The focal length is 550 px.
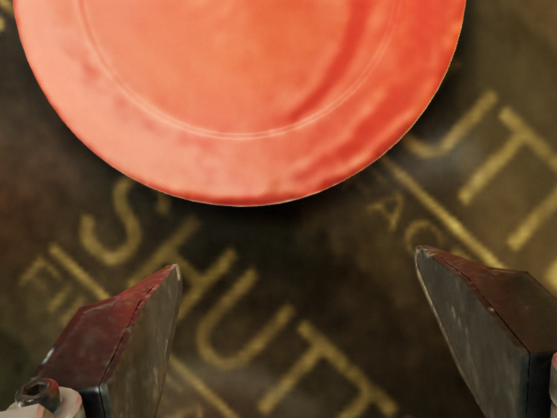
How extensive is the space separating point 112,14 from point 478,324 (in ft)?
0.407

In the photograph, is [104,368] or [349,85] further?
[349,85]

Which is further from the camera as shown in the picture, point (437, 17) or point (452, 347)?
point (437, 17)

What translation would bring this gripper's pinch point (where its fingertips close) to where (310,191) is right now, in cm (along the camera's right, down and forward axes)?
(0.4, -1.9, 1.4)

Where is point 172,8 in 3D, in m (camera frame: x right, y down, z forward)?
(-0.029, -0.056, 0.153)

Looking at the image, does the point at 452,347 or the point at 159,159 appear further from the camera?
the point at 159,159

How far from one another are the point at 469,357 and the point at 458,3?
0.099 metres

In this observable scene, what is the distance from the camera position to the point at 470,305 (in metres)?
0.098

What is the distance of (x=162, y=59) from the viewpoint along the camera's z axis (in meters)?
0.153

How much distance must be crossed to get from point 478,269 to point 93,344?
0.072 meters

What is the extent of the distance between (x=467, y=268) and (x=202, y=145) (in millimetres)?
78

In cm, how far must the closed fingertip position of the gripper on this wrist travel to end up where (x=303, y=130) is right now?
3.8

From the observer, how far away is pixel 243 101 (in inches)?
6.02

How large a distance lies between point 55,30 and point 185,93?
1.55 inches

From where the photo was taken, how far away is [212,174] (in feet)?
0.498

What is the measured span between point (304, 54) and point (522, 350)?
10.2cm

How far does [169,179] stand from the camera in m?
0.152

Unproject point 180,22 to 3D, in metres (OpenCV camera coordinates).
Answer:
(-0.027, -0.052, 0.153)

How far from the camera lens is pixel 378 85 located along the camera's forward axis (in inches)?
5.96

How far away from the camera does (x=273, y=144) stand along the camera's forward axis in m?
0.152

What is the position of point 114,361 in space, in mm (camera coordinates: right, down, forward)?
(-25, 23, 83)

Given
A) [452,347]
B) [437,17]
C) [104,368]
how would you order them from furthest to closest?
[437,17]
[452,347]
[104,368]

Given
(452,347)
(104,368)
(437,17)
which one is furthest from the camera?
(437,17)

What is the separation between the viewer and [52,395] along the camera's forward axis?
70mm

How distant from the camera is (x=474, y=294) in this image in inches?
3.74

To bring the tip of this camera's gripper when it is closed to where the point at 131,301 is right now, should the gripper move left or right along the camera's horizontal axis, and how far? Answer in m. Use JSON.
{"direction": "left", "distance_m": 0.032}
